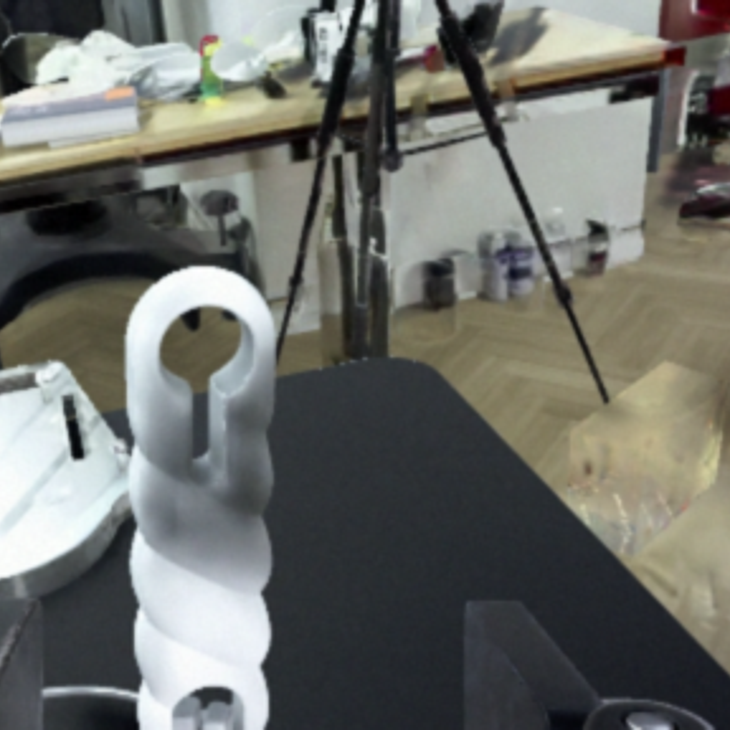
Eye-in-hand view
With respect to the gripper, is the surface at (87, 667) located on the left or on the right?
Left.
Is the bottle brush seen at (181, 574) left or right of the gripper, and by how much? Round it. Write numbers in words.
Left one centimetre.
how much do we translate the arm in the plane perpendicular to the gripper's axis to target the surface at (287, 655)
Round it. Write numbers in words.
Right three centimetres, down sixteen centimetres.
